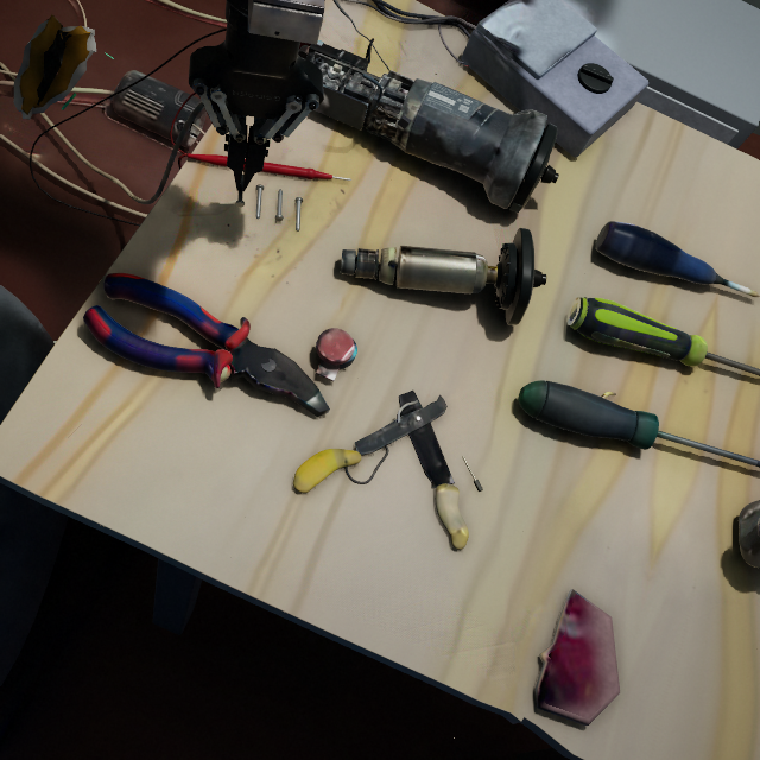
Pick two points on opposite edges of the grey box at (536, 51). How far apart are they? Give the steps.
Actual size ≈ 15.6 cm
Edges: (492, 13), (617, 120)
Size in pixels = √((617 - 492)² + (120 - 13)²) = 165 px
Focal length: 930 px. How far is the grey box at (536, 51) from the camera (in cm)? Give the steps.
Depth = focal length × actual size / size in pixels = 930 × 15.6 / 165 = 87.9 cm
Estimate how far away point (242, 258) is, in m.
0.758
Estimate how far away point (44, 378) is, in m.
0.677
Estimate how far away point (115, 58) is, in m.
1.436
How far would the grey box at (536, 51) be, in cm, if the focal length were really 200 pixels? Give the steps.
Depth = focal length × actual size / size in pixels = 200 × 15.6 / 165 = 18.9 cm
